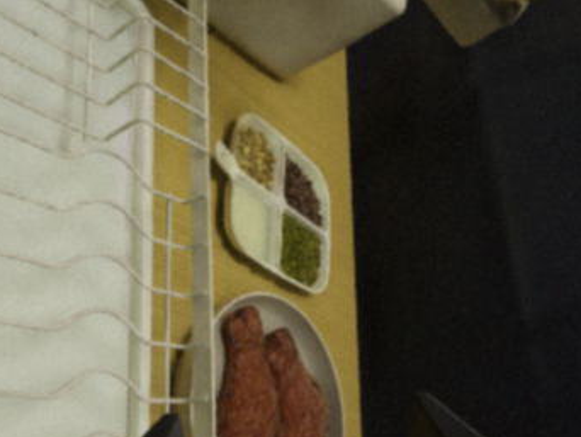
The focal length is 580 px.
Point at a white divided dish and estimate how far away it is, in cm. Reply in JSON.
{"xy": [257, 240], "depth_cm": 57.6}
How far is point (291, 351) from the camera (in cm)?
54.8
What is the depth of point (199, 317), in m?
0.39
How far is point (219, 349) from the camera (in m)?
0.50
